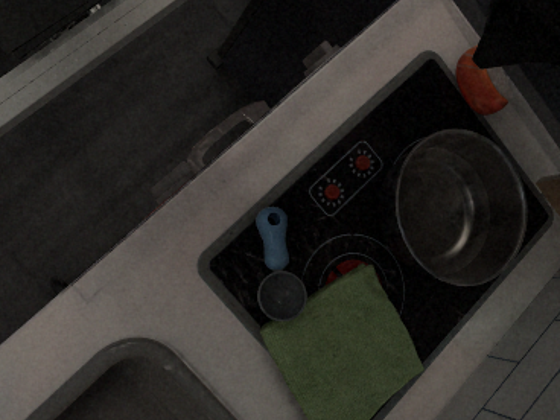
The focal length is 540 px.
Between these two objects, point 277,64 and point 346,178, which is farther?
point 277,64

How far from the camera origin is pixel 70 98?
0.987 metres

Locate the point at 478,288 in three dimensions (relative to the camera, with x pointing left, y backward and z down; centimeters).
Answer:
(-17.0, -47.8, 6.8)

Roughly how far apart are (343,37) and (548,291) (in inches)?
17.50

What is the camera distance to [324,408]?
0.406 meters

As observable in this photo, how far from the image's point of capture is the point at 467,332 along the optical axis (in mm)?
475

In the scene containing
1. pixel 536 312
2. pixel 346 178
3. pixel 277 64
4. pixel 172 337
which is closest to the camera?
pixel 172 337

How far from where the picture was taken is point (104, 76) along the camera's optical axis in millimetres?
1013

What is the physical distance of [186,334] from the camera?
389mm

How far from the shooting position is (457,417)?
439 millimetres

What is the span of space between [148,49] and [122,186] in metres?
0.272

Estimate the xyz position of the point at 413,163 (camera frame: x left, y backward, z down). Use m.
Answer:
(-0.110, -0.464, -0.038)

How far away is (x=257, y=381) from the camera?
15.92 inches

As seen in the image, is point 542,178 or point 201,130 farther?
point 201,130

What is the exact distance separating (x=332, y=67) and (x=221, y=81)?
677 mm

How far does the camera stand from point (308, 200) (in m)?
0.429

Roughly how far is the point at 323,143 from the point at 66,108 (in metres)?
0.704
